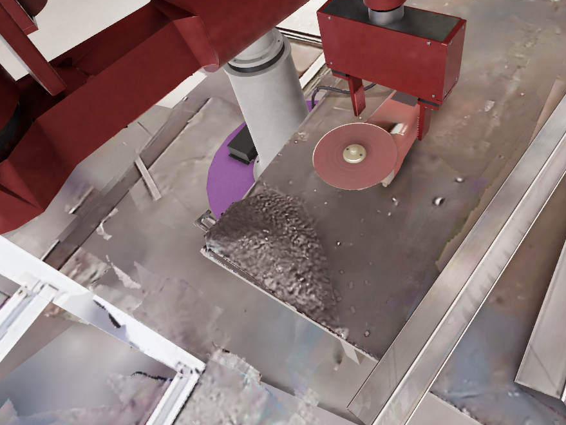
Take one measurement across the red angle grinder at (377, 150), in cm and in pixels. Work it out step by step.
True size: about 8.8 cm
Endpoints: (360, 123), (393, 176)
Size in the image = sqrt((393 - 360)^2 + (176 - 123)^2) = 62 px
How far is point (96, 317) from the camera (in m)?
0.923
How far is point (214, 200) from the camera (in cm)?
124.7
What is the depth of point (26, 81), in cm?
21.4
